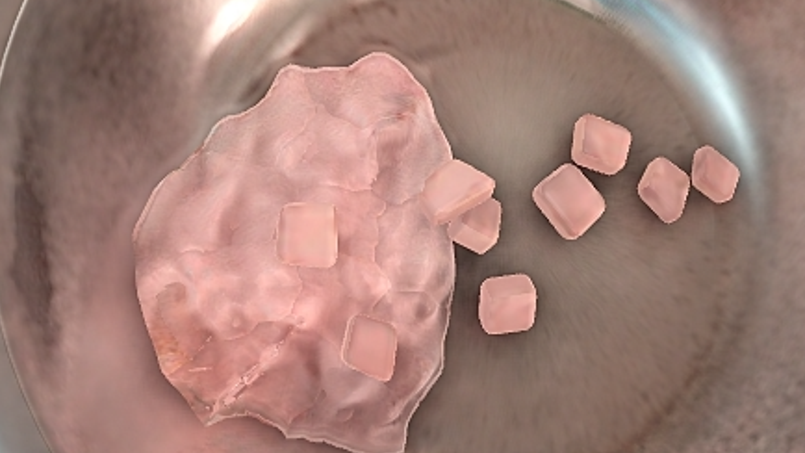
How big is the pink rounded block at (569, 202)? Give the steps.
Actual size ≈ 2.0 cm
Edge pixels: (547, 176), (589, 225)
Size in pixels = √((589 − 547)² + (225 − 176)²) = 65 px
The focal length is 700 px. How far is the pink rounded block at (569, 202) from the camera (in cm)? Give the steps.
Depth = focal length × actual size / size in pixels = 700 × 2.0 / 65 = 21.5 cm
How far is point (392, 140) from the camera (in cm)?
19.1
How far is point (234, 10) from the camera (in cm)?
20.9
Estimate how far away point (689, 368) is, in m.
0.203
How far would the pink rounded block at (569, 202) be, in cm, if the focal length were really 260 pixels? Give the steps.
Depth = focal length × actual size / size in pixels = 260 × 2.0 / 65 = 8.0 cm
